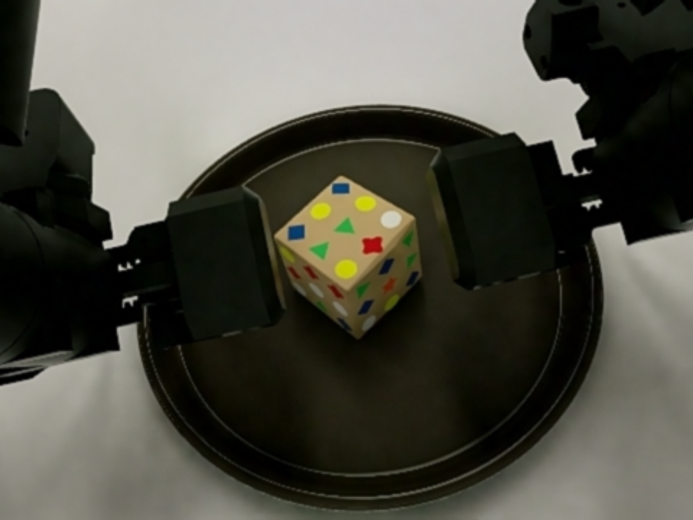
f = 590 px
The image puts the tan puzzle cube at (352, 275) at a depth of 297 mm.
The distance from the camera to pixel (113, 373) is 349 mm.
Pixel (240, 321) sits 245 mm from the camera.
